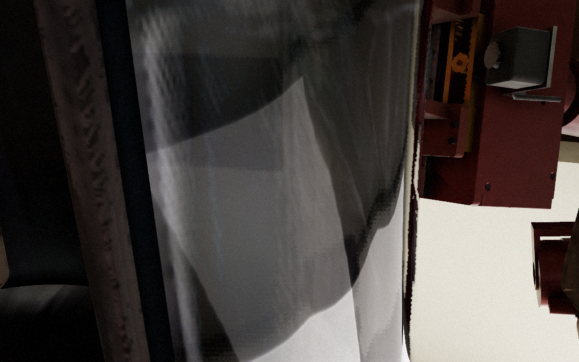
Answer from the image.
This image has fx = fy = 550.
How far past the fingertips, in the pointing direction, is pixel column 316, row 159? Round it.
1 cm.

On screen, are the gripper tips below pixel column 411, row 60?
Yes.

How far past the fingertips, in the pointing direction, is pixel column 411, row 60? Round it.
3 cm.

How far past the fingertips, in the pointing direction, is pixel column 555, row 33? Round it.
18 cm.

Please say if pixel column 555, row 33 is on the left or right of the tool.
Right.

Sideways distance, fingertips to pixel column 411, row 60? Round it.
Right 2 cm.

